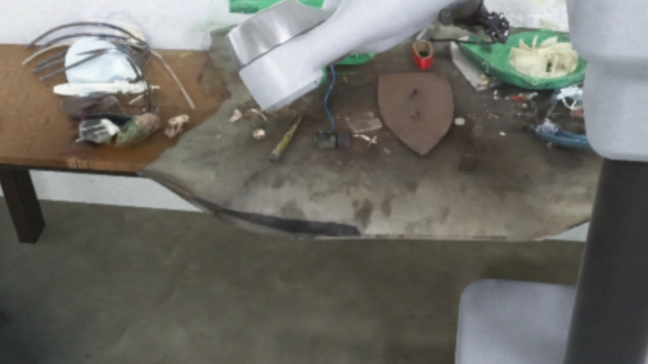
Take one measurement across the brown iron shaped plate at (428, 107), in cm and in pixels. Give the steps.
Real size ≈ 13.2 cm
Edges: (381, 114), (452, 114)
Apparent size = 452 - 381 = 71 px
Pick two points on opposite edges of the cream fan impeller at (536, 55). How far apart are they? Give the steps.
Real size ≈ 12.6 cm
Edges: (510, 54), (577, 59)
Apparent size = sqrt((577 - 510)^2 + (59 - 54)^2) = 67 px
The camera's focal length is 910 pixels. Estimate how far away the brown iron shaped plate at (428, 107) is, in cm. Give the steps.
Depth = focal length * real size / apparent size = 910 * 13.2 / 71 = 169.2 cm
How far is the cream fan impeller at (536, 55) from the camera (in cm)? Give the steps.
Depth = focal length * real size / apparent size = 910 * 12.6 / 67 = 171.1 cm
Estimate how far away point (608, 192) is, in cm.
128.5
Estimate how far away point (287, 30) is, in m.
1.083
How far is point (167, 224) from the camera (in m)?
2.368
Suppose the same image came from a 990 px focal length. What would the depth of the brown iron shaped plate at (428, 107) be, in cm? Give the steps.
Depth = focal length * real size / apparent size = 990 * 13.2 / 71 = 184.1 cm
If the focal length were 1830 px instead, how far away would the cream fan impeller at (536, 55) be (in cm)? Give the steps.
Depth = focal length * real size / apparent size = 1830 * 12.6 / 67 = 344.1 cm
